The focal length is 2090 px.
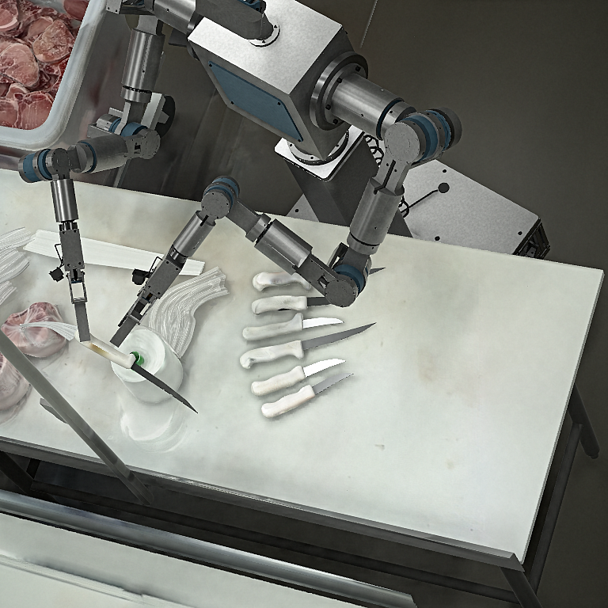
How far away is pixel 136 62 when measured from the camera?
176.60 inches

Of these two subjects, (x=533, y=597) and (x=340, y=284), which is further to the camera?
(x=533, y=597)

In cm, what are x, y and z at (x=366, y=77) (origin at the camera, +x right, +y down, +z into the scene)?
(12.7, -45.9, 423.7)

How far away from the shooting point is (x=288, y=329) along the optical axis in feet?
14.701

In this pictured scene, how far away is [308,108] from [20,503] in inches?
40.80

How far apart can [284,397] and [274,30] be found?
0.781 meters

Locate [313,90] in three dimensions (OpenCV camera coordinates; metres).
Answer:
(0.018, -0.425, 4.172)

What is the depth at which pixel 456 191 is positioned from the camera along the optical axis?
5.099 meters

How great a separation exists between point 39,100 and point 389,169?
4.357ft

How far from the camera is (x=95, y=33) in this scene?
15.907 feet

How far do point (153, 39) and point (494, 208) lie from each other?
102.8 centimetres

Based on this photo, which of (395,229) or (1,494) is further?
(395,229)

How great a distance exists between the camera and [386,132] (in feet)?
13.319

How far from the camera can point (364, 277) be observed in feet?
13.829

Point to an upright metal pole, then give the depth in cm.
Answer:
(43, 386), 392.9 cm

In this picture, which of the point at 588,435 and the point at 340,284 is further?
the point at 588,435

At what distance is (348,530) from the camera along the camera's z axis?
14.155 ft

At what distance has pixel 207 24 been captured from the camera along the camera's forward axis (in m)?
4.228

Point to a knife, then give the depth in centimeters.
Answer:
(108, 353), 426.3 centimeters
